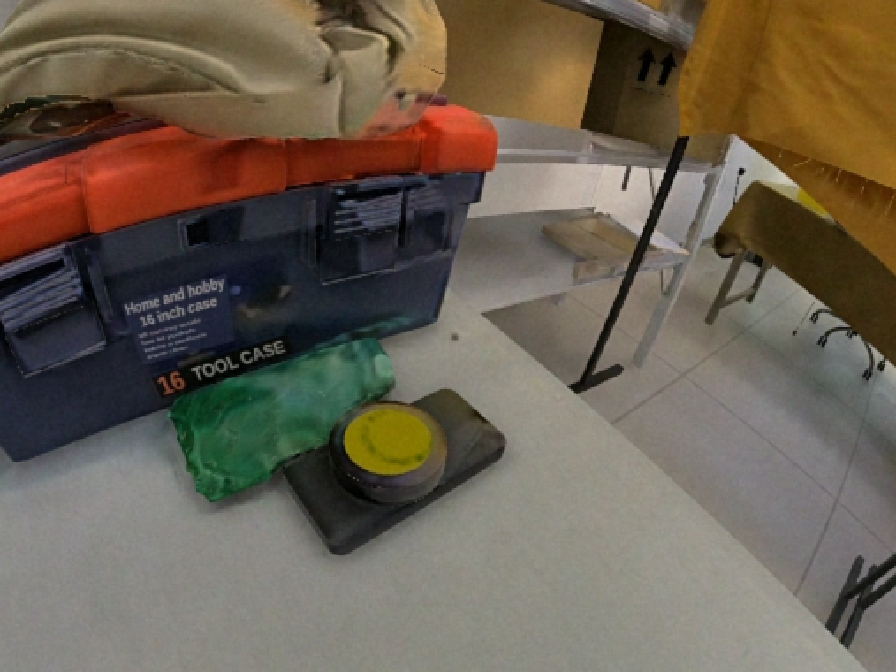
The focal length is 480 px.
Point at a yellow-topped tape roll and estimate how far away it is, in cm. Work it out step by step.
Location: (405, 444)
Opposite edges: (328, 452), (447, 452)
Size in the image = 447 - 328 = 119 px
Real size ~ 6.4 cm
Depth = focal length * real size / size in the image = 480 * 6.4 / 119 = 25.8 cm
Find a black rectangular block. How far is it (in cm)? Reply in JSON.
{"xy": [340, 517], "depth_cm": 24.1}
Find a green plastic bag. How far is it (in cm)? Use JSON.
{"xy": [303, 407], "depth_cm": 28.0}
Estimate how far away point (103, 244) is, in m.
0.189
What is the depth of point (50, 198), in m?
0.160
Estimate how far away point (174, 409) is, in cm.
27.5
